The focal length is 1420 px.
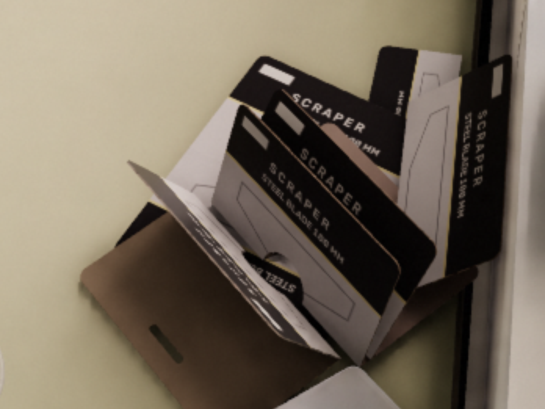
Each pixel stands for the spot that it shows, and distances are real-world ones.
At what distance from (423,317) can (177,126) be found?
0.553ft

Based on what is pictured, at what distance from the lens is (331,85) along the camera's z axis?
0.731 m

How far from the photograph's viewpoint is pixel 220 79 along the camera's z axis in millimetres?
746

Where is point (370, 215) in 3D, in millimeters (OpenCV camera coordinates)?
(44, 5, 632)

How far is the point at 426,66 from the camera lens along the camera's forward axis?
0.741m

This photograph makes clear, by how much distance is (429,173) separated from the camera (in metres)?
0.674

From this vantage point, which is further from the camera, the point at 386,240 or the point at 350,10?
the point at 350,10

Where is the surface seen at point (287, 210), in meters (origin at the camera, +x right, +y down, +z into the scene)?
(0.007, 0.003, 0.650)

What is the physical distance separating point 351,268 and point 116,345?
118 millimetres

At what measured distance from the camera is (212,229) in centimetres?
66.2

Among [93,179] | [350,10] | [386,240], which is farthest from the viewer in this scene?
[350,10]

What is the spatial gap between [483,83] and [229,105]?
0.442 ft

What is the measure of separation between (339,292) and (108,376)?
0.112 metres

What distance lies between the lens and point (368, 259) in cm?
61.4

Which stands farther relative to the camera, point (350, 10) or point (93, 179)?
point (350, 10)

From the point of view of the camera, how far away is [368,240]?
2.001 ft

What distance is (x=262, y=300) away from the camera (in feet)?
2.032

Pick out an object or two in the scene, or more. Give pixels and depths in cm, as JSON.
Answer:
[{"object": "open packaging card", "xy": [141, 278], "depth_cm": 67.8}, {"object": "folded packaging card", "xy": [335, 281], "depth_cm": 63.8}]
